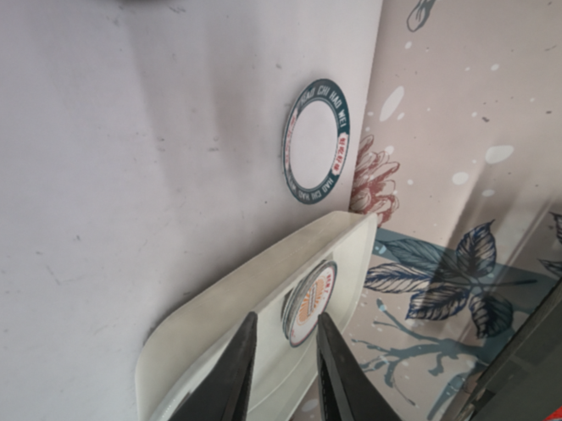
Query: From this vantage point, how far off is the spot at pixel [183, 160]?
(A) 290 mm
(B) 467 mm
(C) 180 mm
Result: C
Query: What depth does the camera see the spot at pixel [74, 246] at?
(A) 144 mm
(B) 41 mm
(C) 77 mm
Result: A
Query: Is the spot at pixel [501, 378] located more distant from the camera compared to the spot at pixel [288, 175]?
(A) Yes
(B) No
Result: A
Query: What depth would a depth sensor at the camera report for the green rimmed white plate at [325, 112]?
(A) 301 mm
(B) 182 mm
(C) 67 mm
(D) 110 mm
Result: A
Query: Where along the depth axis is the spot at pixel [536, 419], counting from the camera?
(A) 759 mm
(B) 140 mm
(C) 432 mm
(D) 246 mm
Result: D
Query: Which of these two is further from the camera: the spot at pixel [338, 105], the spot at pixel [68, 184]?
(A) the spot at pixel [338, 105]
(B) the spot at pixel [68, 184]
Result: A
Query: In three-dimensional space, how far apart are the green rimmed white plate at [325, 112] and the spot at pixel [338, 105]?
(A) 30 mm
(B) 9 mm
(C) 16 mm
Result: A
